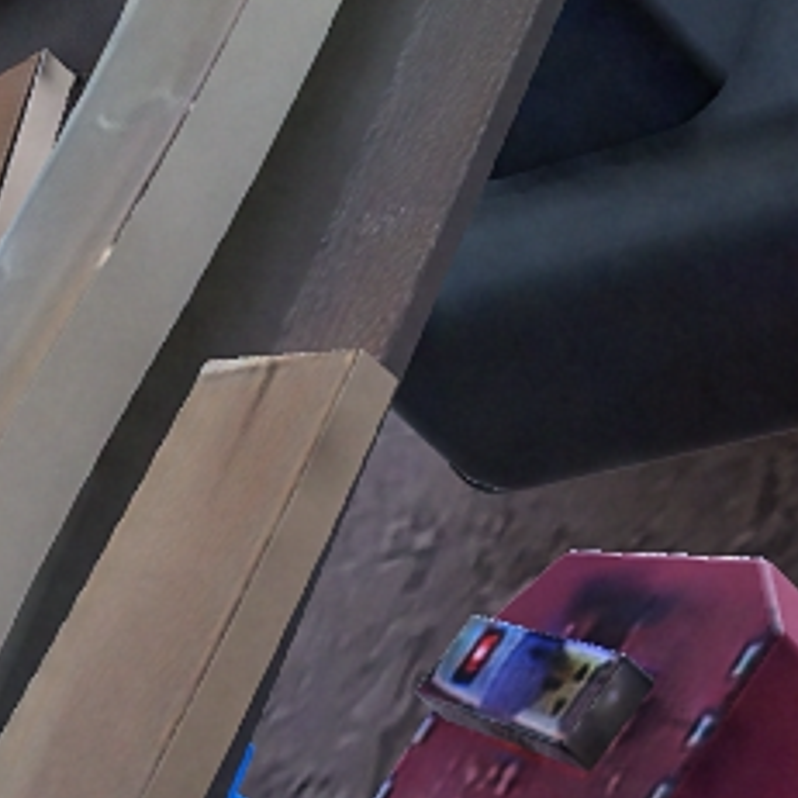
I'm curious how wide the small rectangular box is. Report lengths in metres. -> 0.05 metres.
What's the as-the-crow-flies distance from the small rectangular box at x=509, y=689 to the light brown board at x=95, y=785? Report lengths in metres. -> 0.92 metres.
How far away does the small rectangular box sit from the point where this was shot? Report lengths in metres. -> 1.99 metres.
